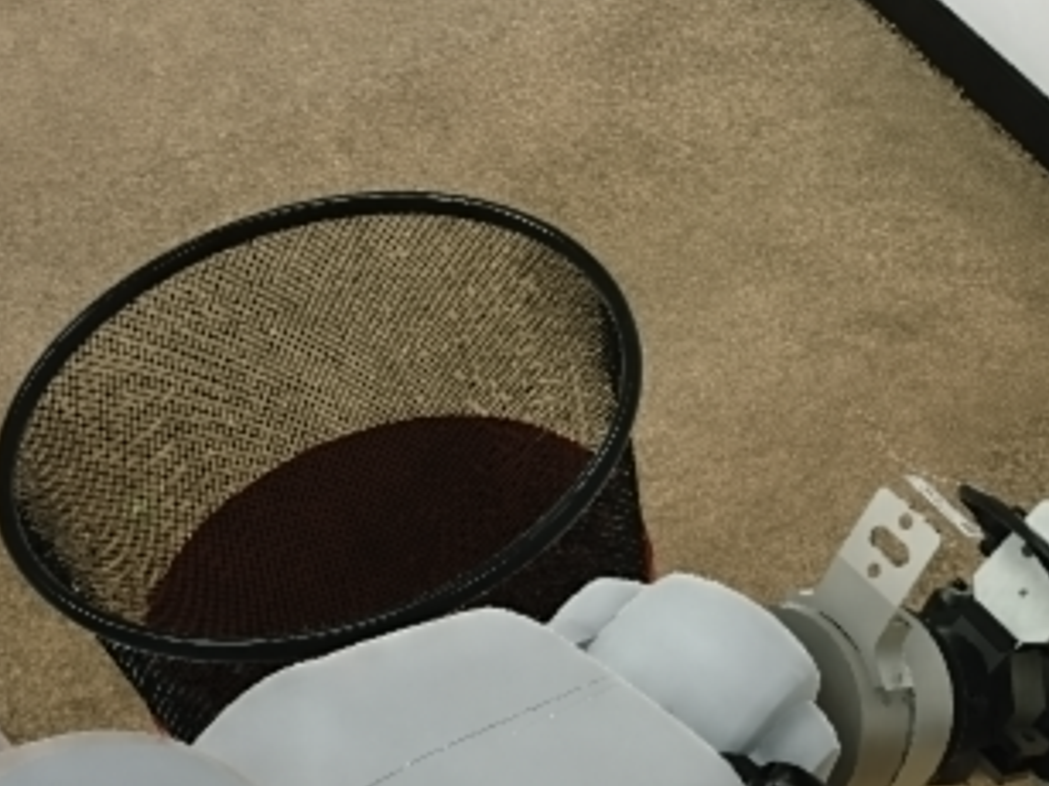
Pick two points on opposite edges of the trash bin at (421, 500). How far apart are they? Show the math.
Actual size: about 23.2 cm
Opposite edges: (7, 552), (642, 336)
Size in the image = sqrt((642 - 7)^2 + (552 - 336)^2) = 671 px
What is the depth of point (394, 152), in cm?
131.5
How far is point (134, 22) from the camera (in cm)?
144.4
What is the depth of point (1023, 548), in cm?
77.9
